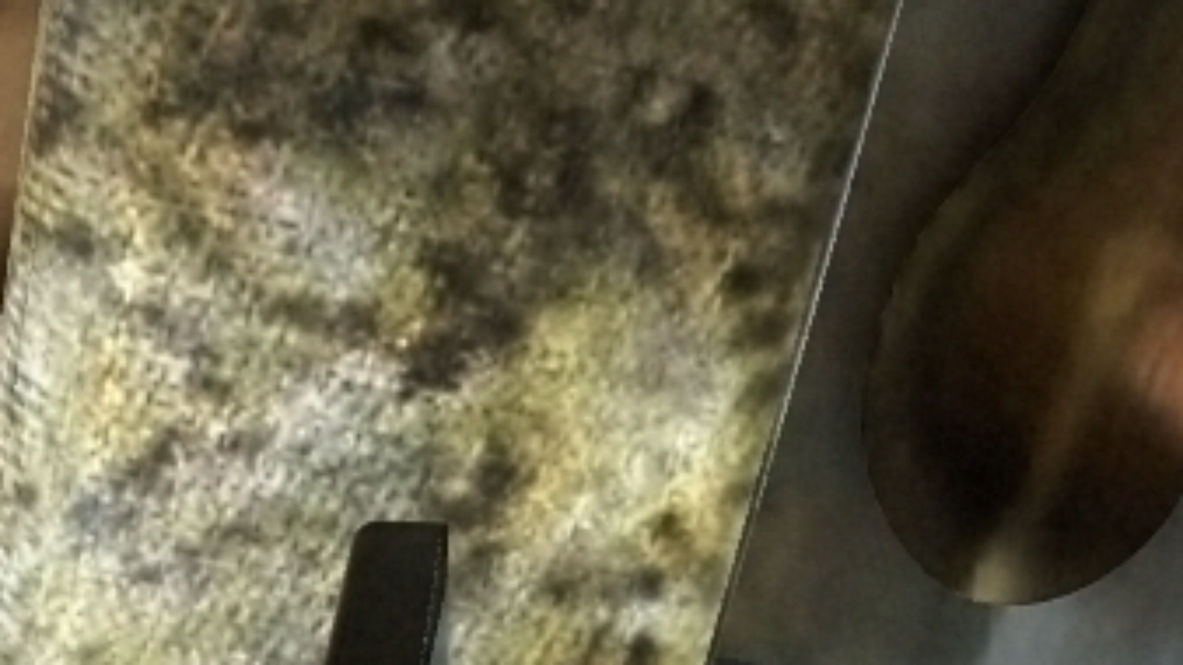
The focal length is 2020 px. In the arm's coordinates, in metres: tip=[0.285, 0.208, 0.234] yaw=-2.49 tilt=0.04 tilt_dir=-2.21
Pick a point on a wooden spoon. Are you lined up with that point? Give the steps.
Wooden spoon: pixel (1034, 341)
Where the gripper would land: (723, 65)
Gap right in the picture ~ 0.063 m
Gap up in the picture ~ -0.052 m
Picture right, in the arm's axes = (cos(yaw), sin(yaw)) = (cos(-2.49), sin(-2.49)) = (-0.795, -0.606)
Picture up, in the arm's axes = (-sin(yaw), cos(yaw)) = (0.606, -0.795)
Move = gap right * picture right + gap up * picture up = 0.063 * (-0.795, -0.606) + (-0.052) * (0.606, -0.795) = (-0.082, 0.003) m
New position = tip + move = (0.285, 0.208) + (-0.082, 0.003) = (0.203, 0.211) m
Distance to move = sqrt((-0.082)**2 + 0.003**2) = 0.082 m
Lined up (within 0.02 m)? 0.082 >= 0.02, so no
